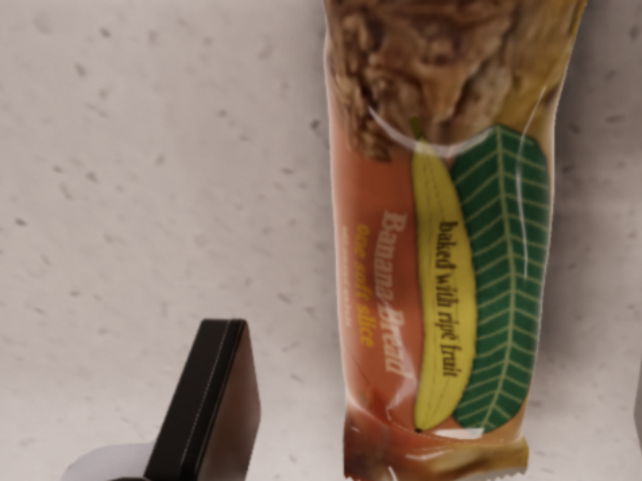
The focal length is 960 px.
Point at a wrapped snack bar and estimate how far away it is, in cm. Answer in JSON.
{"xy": [468, 158], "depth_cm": 16.2}
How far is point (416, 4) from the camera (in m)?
0.158
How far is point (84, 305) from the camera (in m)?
0.213
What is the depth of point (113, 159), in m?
0.193
